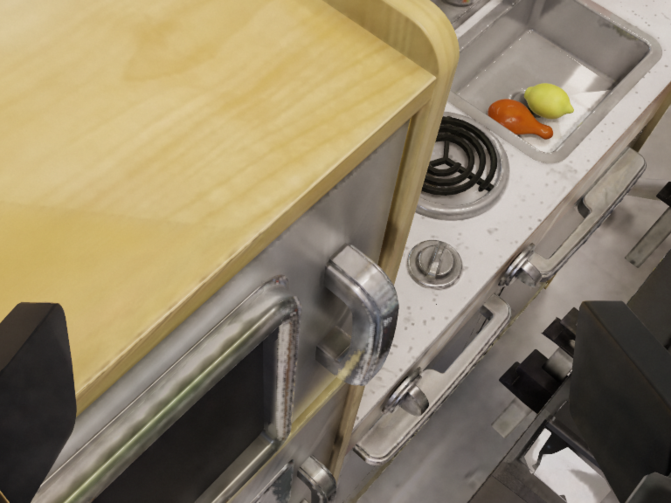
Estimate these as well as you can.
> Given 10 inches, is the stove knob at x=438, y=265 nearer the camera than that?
no
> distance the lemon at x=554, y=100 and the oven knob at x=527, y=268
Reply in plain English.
The oven knob at x=527, y=268 lies at a distance from the lemon at x=554, y=100 of about 9.1 inches.
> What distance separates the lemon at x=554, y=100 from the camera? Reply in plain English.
The estimated depth of the lemon at x=554, y=100 from the camera is 36.2 inches.
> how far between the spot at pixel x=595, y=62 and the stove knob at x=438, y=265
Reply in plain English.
The spot at pixel x=595, y=62 and the stove knob at x=438, y=265 are 16.7 inches apart.
